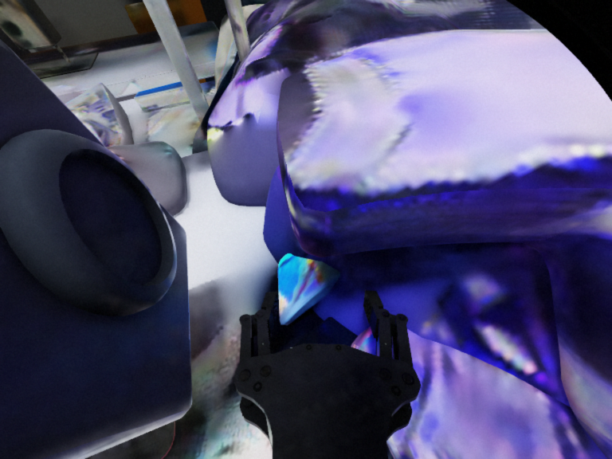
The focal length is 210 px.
Measured from the camera, point (80, 205) is 72 millimetres away.
In camera coordinates, the thread stand @ (242, 49) has a depth of 274 millimetres.
For the black hand wheel @ (57, 198) versus point (205, 393), closer to the camera is the black hand wheel @ (57, 198).
Between point (199, 377) and point (366, 429), the more distant from the lens is point (199, 377).
Along the camera's viewing axis, point (530, 161) is 84 millimetres out.
The camera is separated from point (236, 290) by 234 millimetres.
Measured point to point, the thread stand @ (242, 49) and the black hand wheel @ (57, 198) are 315 millimetres apart.
